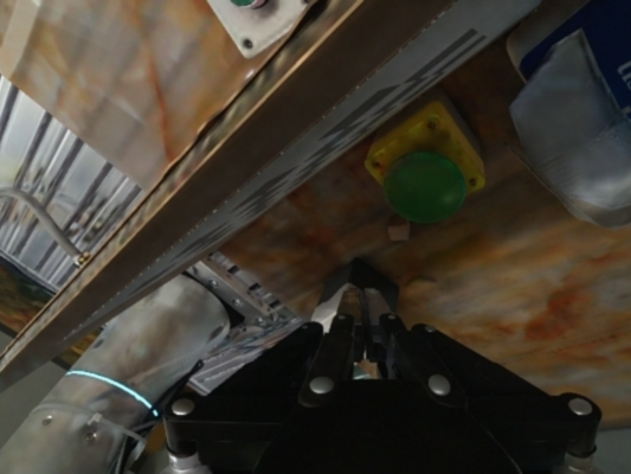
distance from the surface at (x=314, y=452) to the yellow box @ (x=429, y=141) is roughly 23.9 centimeters
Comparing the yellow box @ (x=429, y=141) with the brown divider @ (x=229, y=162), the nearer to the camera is the brown divider.
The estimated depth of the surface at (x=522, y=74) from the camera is 22.0 centimeters.
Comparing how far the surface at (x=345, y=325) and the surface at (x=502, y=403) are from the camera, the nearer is the surface at (x=502, y=403).
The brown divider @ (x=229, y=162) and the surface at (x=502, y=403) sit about 9.5 centimeters from each other.
